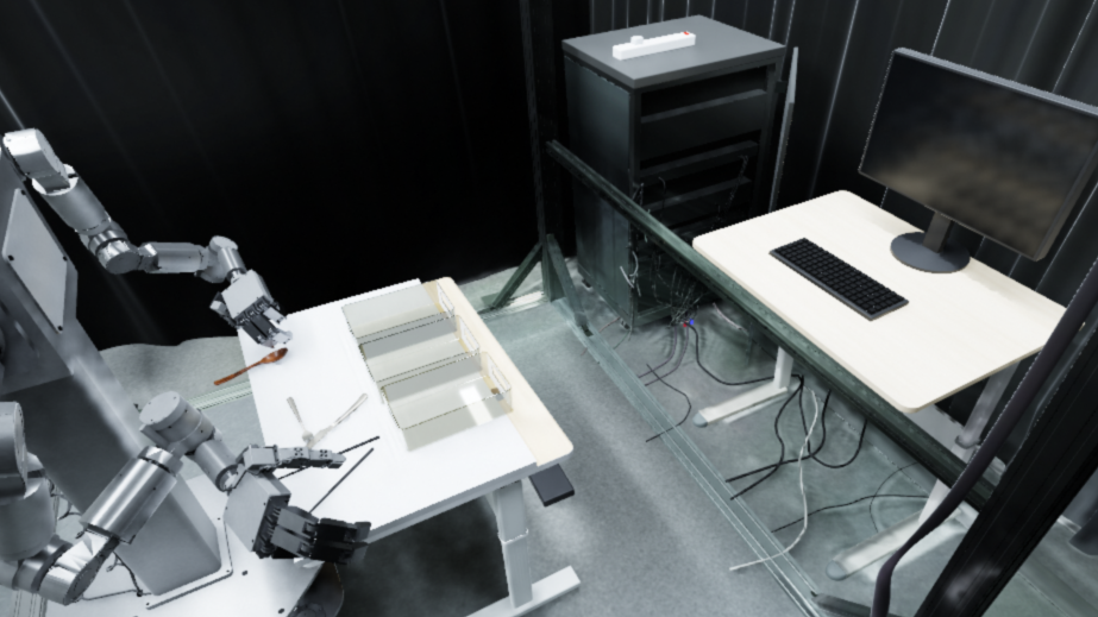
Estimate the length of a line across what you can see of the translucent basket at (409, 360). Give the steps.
Actual span ≈ 28.3 cm
Opposite edges: (368, 376), (465, 323)
Apparent span = √((465 − 368)² + (376 − 323)²) = 111 px
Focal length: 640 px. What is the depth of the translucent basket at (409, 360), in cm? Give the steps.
Depth = focal length × actual span ÷ apparent span = 640 × 28.3 ÷ 111 = 163.2 cm
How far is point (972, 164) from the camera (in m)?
1.48
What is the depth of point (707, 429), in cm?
229.5
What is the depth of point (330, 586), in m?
1.60
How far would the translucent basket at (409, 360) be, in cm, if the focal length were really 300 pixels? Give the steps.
Depth = focal length × actual span ÷ apparent span = 300 × 28.3 ÷ 111 = 76.5 cm
